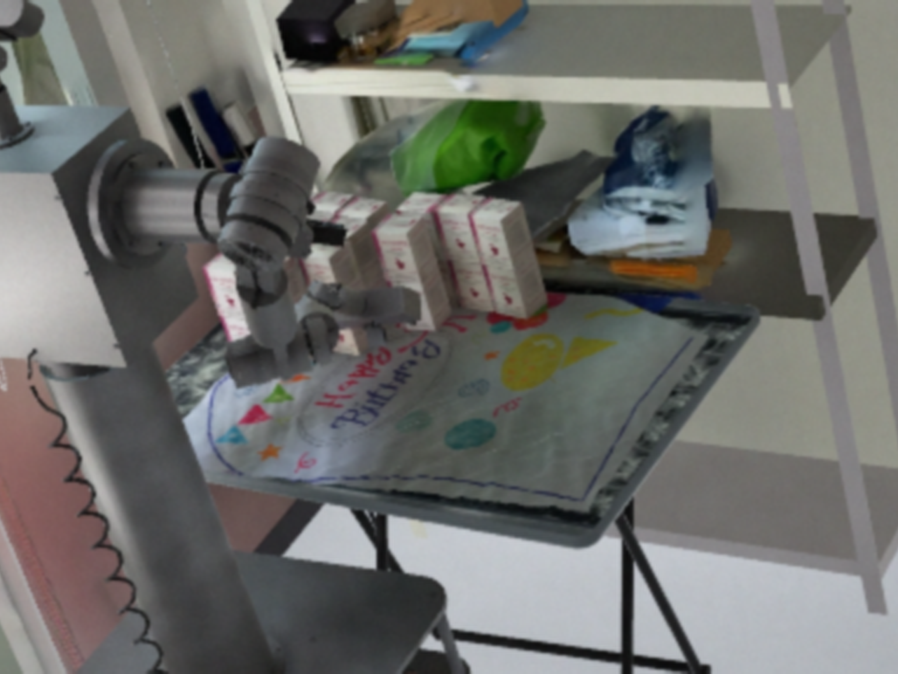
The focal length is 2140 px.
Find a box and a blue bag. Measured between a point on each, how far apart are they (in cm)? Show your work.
Box: pixel (517, 293), depth ≈ 346.0 cm
Blue bag: pixel (634, 181), depth ≈ 353.9 cm
Offset in the image plane ≈ 26.9 cm
Depth offset = 353.9 - 346.0 = 7.9 cm
Distance = √(offset in the image plane² + depth offset²) = √(26.9² + 7.9²) = 28.0 cm
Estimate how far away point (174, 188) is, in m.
2.653
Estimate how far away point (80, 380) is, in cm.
287.5
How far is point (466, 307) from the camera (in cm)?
355.7
